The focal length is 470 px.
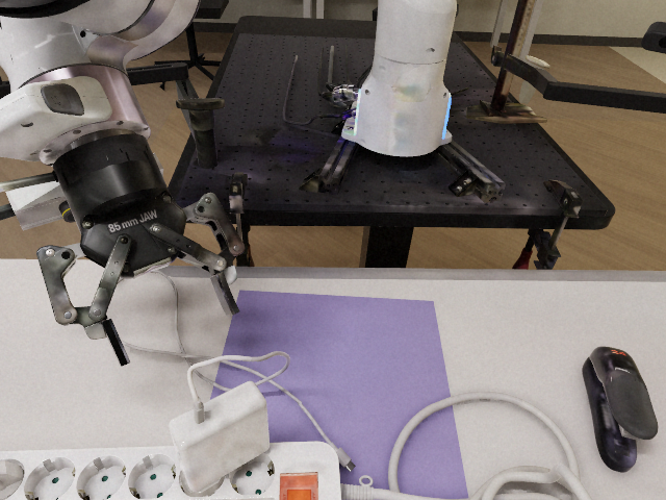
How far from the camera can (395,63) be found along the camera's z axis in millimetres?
681

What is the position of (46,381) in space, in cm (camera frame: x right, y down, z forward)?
(-31.3, 14.4, 51.2)

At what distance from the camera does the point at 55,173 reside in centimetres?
36.1

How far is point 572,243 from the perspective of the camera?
6.368 ft

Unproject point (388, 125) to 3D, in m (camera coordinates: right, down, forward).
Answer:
(0.086, -0.192, 0.731)

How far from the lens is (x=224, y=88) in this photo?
1.028 meters

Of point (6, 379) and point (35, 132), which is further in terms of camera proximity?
point (6, 379)

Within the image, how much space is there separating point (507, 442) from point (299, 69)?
95.8 centimetres

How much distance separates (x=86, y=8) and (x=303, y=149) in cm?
53.7

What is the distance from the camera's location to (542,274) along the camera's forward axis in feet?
2.254

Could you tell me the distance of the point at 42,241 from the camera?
1.810m

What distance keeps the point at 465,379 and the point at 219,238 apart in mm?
320

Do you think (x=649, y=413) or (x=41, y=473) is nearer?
(x=41, y=473)

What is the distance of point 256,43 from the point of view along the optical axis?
1.300 m

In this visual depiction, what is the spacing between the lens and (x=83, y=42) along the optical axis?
34.8 centimetres

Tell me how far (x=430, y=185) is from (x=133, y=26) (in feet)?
1.685

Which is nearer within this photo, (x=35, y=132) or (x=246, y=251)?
(x=35, y=132)
